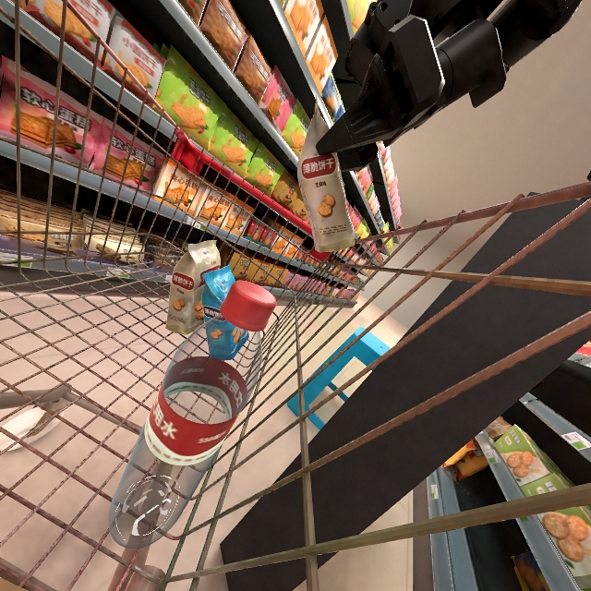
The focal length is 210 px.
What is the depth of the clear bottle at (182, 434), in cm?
15.1
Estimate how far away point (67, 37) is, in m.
0.555
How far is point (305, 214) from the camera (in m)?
1.672
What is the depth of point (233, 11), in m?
0.747
